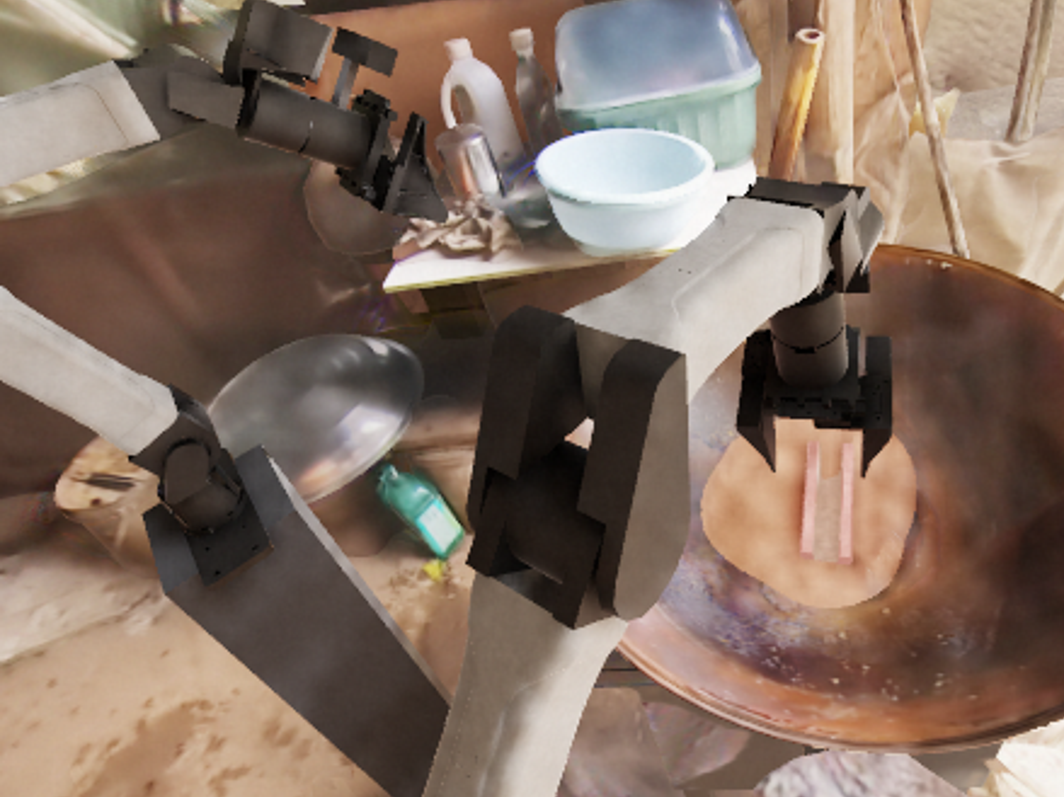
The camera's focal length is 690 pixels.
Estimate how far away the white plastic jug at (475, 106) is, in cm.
128.4
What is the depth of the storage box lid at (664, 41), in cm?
107.5
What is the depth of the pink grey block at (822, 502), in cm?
64.7
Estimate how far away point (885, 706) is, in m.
0.471
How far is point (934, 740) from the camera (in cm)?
41.5
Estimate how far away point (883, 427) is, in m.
0.545
